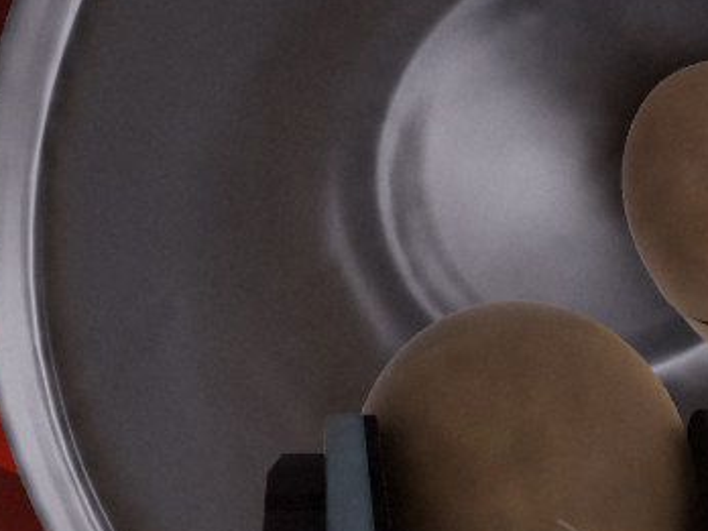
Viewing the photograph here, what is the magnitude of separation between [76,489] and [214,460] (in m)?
0.036

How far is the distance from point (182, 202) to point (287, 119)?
3.0cm

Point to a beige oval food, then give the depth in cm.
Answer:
(694,184), 21.1 cm

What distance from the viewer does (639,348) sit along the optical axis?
0.850 feet

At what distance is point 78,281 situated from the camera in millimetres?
182

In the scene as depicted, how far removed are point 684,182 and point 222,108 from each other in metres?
0.077

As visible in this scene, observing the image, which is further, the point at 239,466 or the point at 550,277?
the point at 550,277

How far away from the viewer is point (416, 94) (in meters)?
0.244

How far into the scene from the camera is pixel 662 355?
0.853 feet

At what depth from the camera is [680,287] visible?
22.1 centimetres

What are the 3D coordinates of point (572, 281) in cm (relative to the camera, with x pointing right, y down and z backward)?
(4.2, 0.3, -25.3)

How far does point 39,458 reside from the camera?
18.2cm

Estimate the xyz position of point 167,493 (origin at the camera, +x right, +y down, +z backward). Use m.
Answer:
(-0.029, 0.035, -0.200)

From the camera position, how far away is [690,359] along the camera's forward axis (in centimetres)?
26.0

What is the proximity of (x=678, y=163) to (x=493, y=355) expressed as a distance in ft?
0.228

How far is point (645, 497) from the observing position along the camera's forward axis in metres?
0.146
